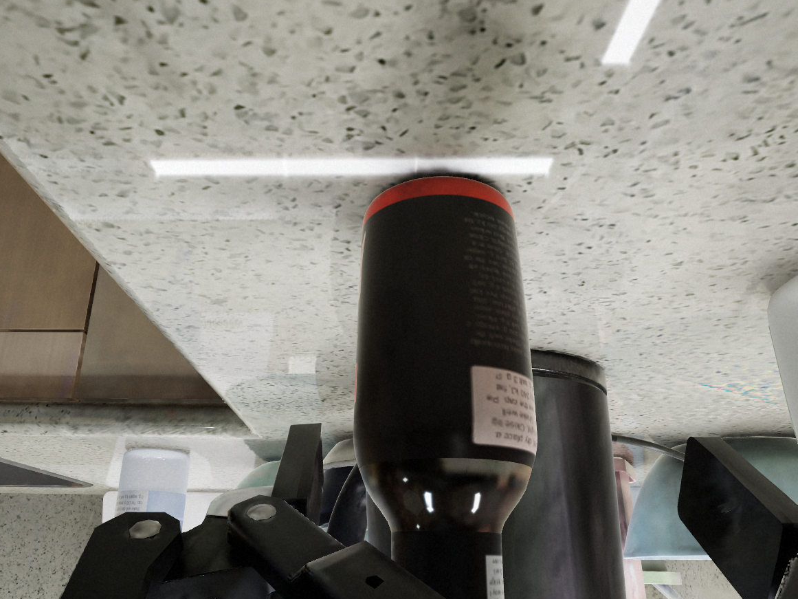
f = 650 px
Query: How far is the spot at pixel 561,399 displaced sideways from the gripper fingers? No need to be exact.
Result: Right by 0.07 meters.
Query: Which way, and how far, should the hand shift sideways to be centered on the spot at pixel 594,422? No need to be exact.
Result: Right by 0.09 meters.
Query: Does the spot at pixel 297,320 lie on the left-hand or right-hand side of the gripper?
Result: Left.
Query: Along the gripper's pointing direction, how far is the fingertip plane from the spot at pixel 561,399? No need to be exact.
Result: About 0.17 meters.
Query: Along the gripper's pointing direction, would the spot at pixel 594,422 lie beyond a 0.14 meters advance? Answer yes or no.
Result: Yes.
